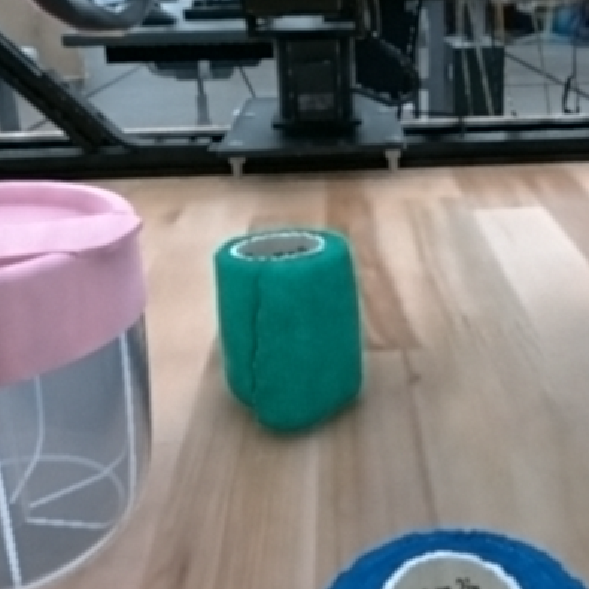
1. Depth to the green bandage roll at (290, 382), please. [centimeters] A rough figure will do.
About 28 cm.
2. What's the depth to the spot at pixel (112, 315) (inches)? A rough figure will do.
About 8 in.
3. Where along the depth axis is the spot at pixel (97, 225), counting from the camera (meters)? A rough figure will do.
About 0.22 m.
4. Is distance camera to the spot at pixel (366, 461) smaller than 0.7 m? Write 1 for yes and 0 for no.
1
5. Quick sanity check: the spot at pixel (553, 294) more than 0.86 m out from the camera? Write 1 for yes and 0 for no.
0
